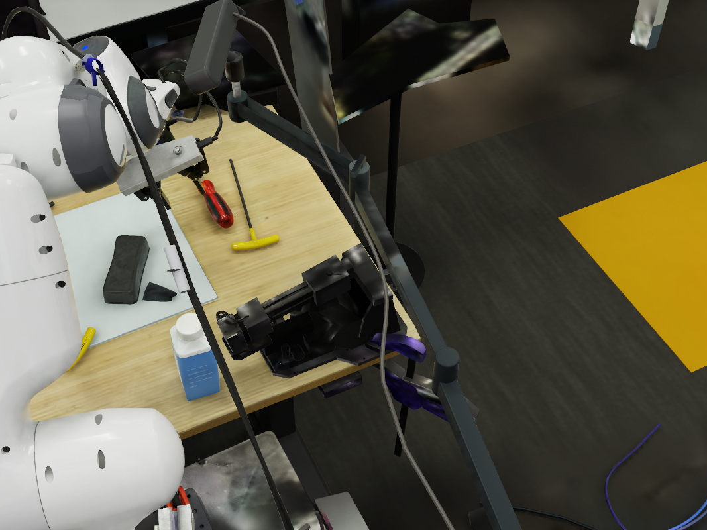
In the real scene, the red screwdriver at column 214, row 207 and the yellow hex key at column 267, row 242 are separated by 0.1 m, point to point.
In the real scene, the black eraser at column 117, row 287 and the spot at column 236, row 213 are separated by 0.3 m, point to point.
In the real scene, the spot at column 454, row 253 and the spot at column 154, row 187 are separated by 1.7 m, point to point.
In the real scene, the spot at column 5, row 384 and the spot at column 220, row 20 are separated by 0.6 m, point to point.
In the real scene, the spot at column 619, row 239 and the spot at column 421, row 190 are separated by 0.6 m, point to point.
